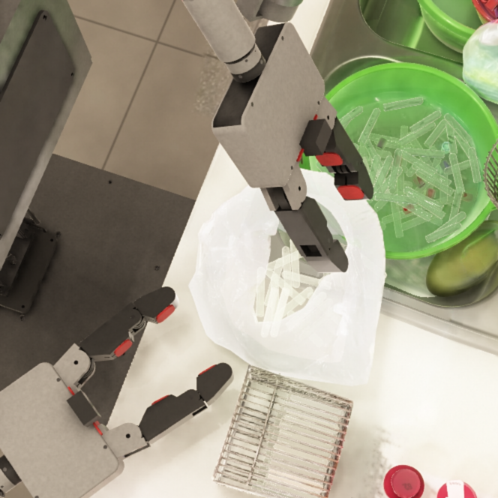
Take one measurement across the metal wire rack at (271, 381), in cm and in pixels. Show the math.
True size ~ 14.8 cm
Edge pixels: (230, 423), (339, 458)
Apparent size = sqrt((339 - 230)**2 + (458 - 423)**2) = 114 px
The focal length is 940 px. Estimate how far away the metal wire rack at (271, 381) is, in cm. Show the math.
Distance = focal length * true size / apparent size = 940 * 14.8 / 114 = 122.0 cm
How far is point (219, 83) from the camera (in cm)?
248.7
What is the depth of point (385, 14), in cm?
166.5
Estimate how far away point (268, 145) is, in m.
1.085
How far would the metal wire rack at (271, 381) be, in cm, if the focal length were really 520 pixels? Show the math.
Distance = focal length * true size / apparent size = 520 * 14.8 / 114 = 67.5 cm
